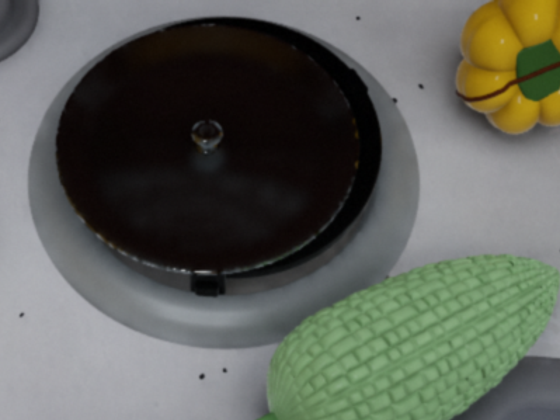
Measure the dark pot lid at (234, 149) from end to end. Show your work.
Actual span ≈ 9.3 cm
Endpoints: (55, 149), (358, 149)
Apparent span = 358 − 55 = 303 px
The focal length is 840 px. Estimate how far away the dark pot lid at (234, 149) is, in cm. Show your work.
Depth = focal length × actual span / apparent span = 840 × 9.3 / 303 = 25.8 cm
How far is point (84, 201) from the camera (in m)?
0.248
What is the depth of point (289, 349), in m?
0.216
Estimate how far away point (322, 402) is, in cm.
20.6
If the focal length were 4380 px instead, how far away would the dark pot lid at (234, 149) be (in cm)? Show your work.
Depth = focal length × actual span / apparent span = 4380 × 9.3 / 303 = 134.4 cm
